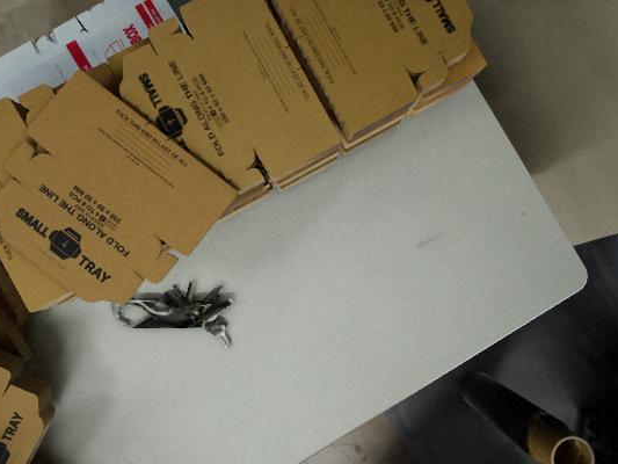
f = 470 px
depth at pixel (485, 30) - 111.1 centimeters
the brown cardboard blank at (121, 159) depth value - 59.6 centimeters
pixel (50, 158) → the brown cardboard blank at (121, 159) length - 8.6 centimeters
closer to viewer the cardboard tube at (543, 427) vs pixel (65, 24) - the cardboard tube at (543, 427)
